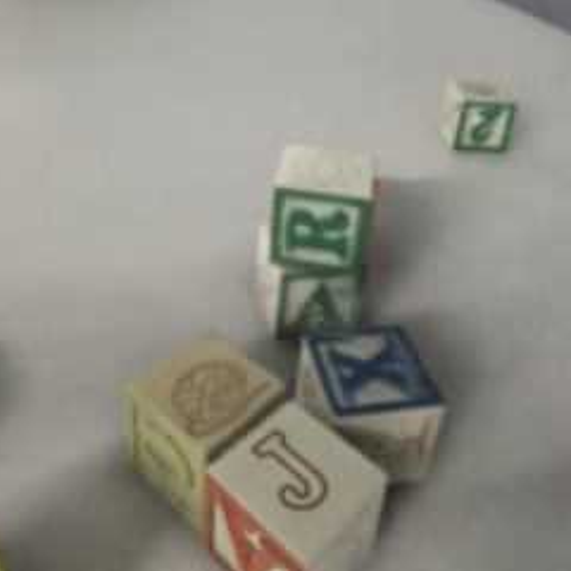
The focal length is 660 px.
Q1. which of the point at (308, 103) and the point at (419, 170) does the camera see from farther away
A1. point at (308, 103)

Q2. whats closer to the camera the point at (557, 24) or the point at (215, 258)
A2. point at (215, 258)

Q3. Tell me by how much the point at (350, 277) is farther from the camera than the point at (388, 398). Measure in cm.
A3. 3.5

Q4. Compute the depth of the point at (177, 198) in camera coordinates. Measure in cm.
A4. 30.0

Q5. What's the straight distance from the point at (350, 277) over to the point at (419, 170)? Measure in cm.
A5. 14.7

